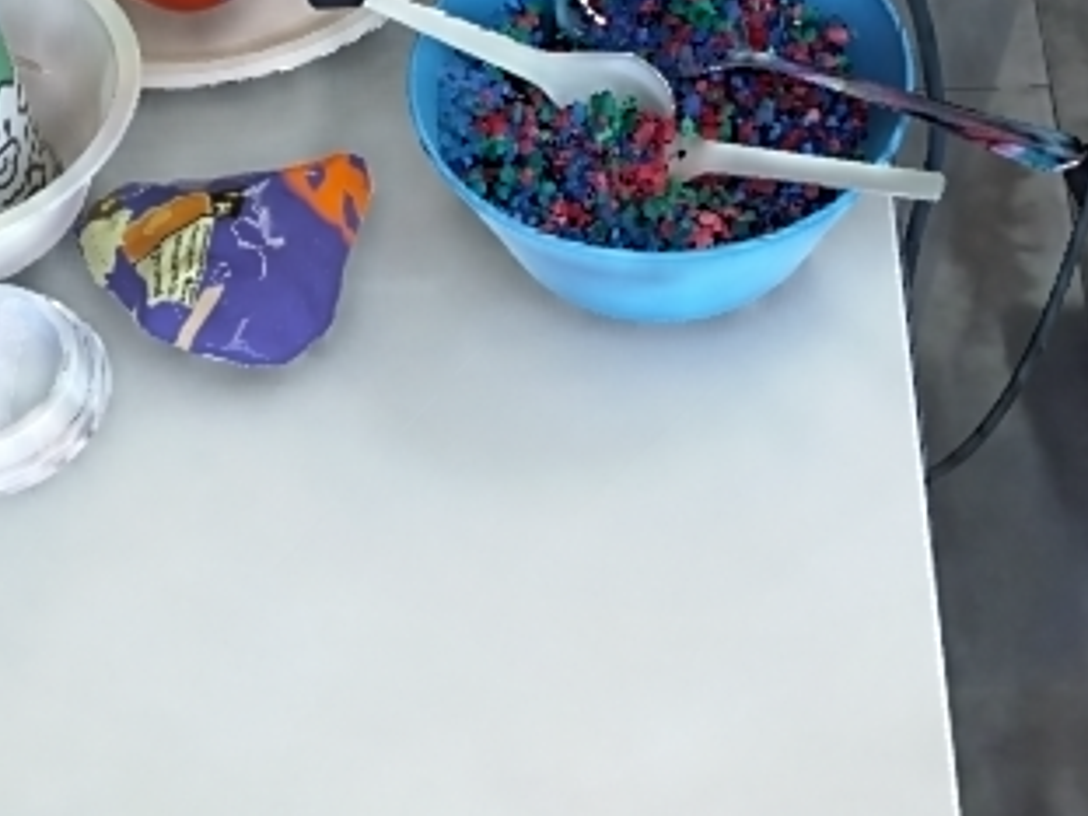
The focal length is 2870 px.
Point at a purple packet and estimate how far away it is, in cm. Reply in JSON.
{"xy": [166, 239], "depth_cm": 99.1}
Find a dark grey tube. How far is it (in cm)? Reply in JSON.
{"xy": [925, 29], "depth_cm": 118.4}
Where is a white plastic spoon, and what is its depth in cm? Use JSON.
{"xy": [582, 71], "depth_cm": 101.0}
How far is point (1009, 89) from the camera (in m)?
2.28
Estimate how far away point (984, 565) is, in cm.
195.4
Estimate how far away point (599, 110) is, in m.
1.01
